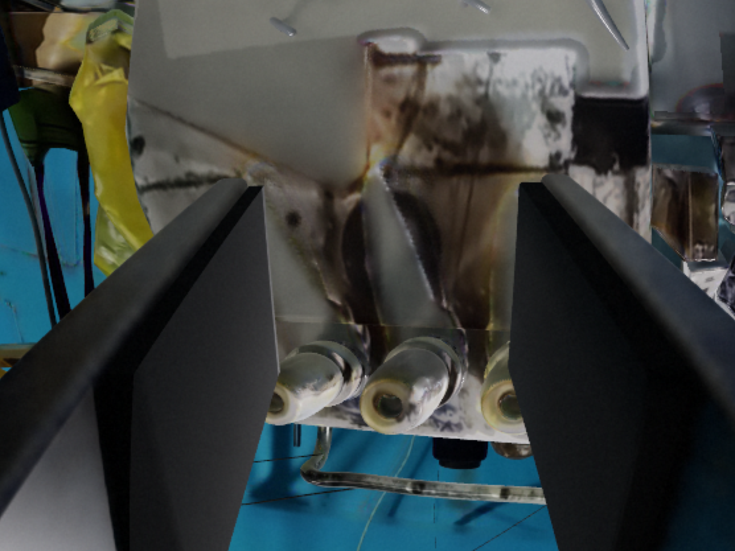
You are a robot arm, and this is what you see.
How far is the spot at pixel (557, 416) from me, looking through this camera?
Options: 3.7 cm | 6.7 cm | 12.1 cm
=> 6.7 cm
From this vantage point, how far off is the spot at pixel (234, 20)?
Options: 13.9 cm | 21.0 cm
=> 21.0 cm
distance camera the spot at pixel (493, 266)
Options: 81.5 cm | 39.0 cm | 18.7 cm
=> 18.7 cm
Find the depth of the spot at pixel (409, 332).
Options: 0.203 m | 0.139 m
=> 0.203 m
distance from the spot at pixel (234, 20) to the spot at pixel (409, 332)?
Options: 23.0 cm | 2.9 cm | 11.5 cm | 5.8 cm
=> 11.5 cm
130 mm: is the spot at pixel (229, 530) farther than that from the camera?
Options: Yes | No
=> No
